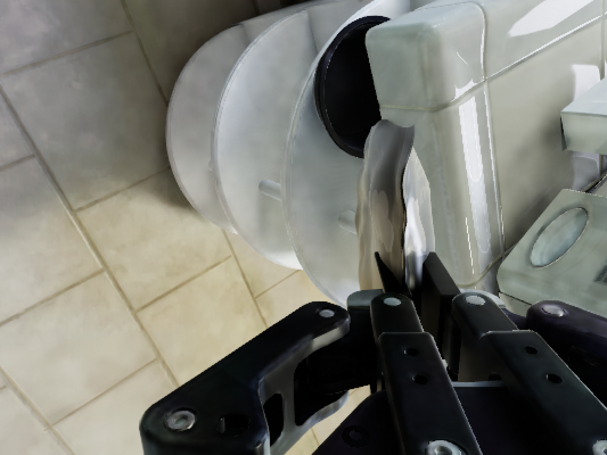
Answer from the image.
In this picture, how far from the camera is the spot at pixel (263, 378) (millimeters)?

97 mm.

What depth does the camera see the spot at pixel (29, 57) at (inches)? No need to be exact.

37 in.

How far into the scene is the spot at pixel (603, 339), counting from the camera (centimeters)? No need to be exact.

11 cm.

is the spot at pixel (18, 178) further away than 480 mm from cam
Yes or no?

Yes.

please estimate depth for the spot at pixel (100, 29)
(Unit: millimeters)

1003 mm.

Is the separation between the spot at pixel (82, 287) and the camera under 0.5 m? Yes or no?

No.

